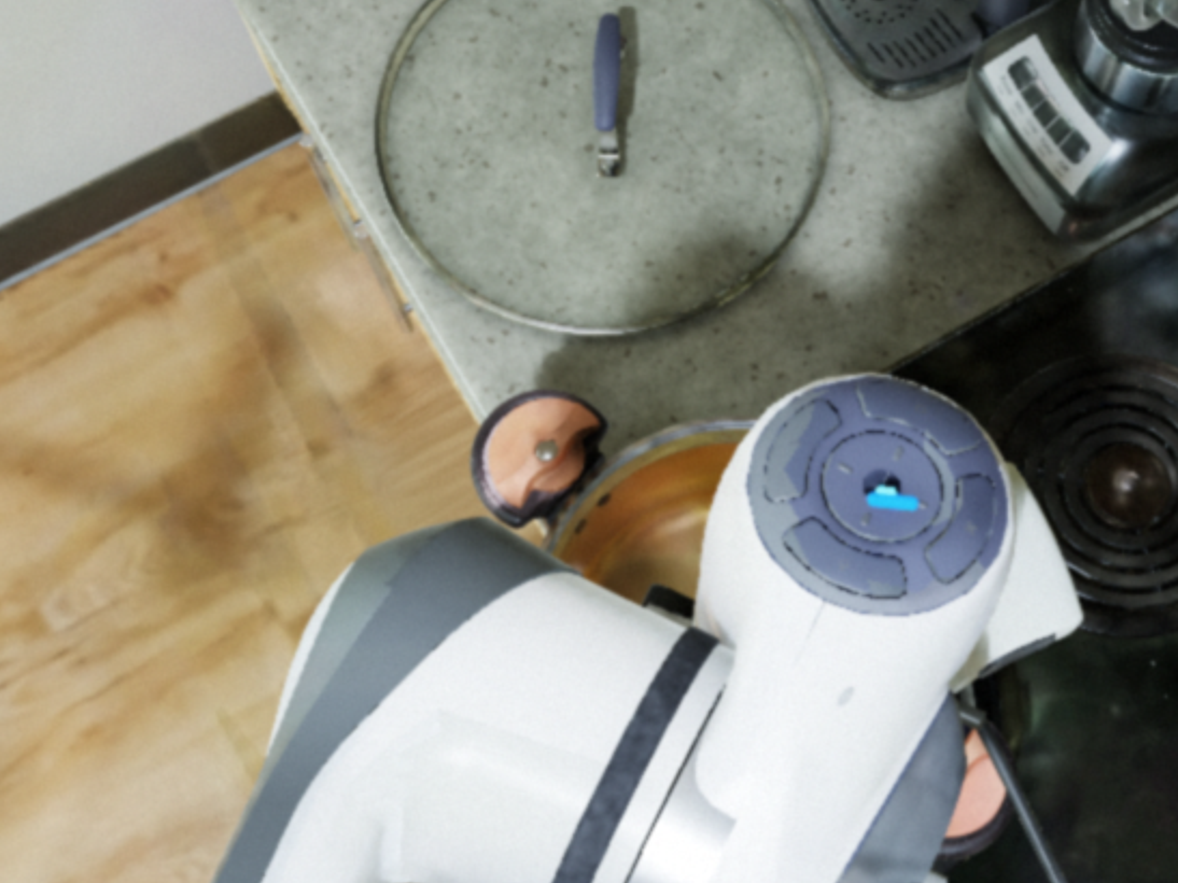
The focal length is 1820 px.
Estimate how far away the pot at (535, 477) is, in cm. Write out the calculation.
True size ~ 8.0 cm
Edge pixels: (487, 509), (581, 397)
Size in pixels = sqrt((581 - 487)**2 + (509 - 397)**2) = 146 px
Depth = focal length * true size / size in pixels = 1820 * 8.0 / 146 = 99.7 cm
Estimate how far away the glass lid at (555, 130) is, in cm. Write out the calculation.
True size ~ 31.4 cm
Edge pixels: (372, 130), (831, 130)
Size in pixels = 831 - 372 = 459 px
Depth = focal length * true size / size in pixels = 1820 * 31.4 / 459 = 124.5 cm
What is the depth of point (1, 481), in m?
2.076
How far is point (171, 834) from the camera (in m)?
1.972
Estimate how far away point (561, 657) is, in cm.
48.1
